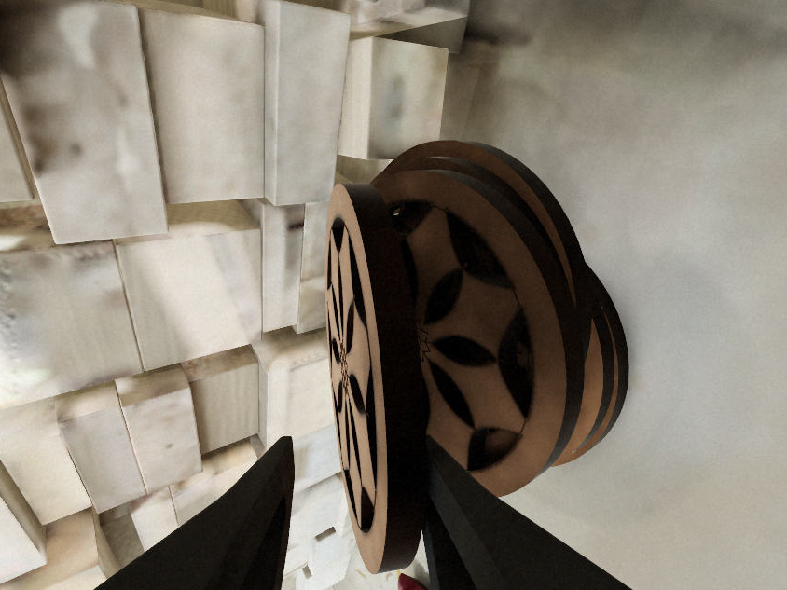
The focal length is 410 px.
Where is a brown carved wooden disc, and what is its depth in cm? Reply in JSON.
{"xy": [374, 349], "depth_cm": 9.7}
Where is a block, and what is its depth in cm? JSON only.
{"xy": [108, 155], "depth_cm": 15.4}
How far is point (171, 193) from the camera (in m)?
0.177
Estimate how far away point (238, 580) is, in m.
0.065
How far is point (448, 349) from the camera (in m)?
0.163
